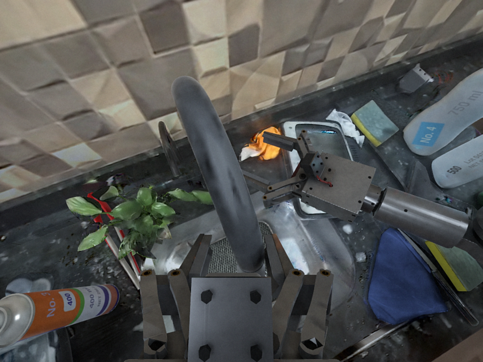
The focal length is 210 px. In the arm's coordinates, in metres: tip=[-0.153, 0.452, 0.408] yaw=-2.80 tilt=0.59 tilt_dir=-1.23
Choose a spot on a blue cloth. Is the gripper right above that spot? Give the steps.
Blue cloth: at (394, 280)
Spot straight below the gripper: (239, 260)
Gap right in the image ≈ 0.328 m
Gap up in the image ≈ -0.045 m
Image right, in the arm's axes = (cos(yaw), sin(yaw)) = (cos(-2.80), sin(-2.80)) = (-0.942, -0.335)
Image up, in the arm's axes = (-sin(yaw), cos(yaw)) = (0.335, -0.942)
Move = gap right × image right + gap up × image up = 0.328 × (-0.942, -0.335) + (-0.045) × (0.335, -0.942) = (-0.324, -0.067) m
New position = tip + move = (-0.153, 0.452) + (-0.324, -0.067) = (-0.477, 0.385) m
Distance to move = √((-0.324)² + (-0.067)²) = 0.331 m
Lined up (within 0.02 m)? 0.331 ≥ 0.02, so no
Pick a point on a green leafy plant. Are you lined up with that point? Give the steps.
Green leafy plant: at (144, 218)
Spot straight below the gripper: (239, 260)
Gap right in the image ≈ -0.179 m
Gap up in the image ≈ 0.064 m
Image right, in the arm's axes = (cos(yaw), sin(yaw)) = (cos(-2.80), sin(-2.80)) = (-0.942, -0.335)
Image up, in the arm's axes = (-sin(yaw), cos(yaw)) = (0.335, -0.942)
Move = gap right × image right + gap up × image up = -0.179 × (-0.942, -0.335) + 0.064 × (0.335, -0.942) = (0.190, 0.000) m
New position = tip + move = (-0.153, 0.452) + (0.190, 0.000) = (0.037, 0.452) m
Distance to move = √(0.190² + 0.000²) = 0.190 m
Lined up (within 0.02 m)? 0.190 ≥ 0.02, so no
